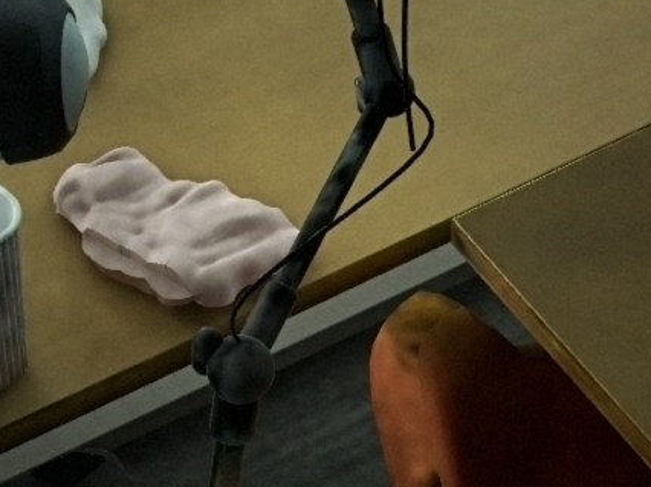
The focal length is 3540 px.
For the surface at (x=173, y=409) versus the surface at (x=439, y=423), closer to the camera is the surface at (x=439, y=423).
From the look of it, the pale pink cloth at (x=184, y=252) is 2.56 m from the camera.
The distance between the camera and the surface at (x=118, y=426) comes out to 3.44 m.
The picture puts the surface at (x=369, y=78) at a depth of 2.29 m.
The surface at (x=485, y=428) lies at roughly 2.63 m from the camera.
